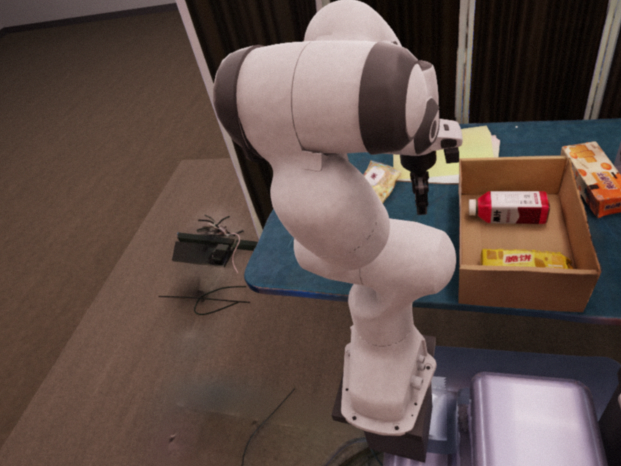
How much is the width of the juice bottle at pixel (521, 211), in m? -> 0.080 meters
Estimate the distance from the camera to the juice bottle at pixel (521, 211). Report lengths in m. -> 1.115 meters
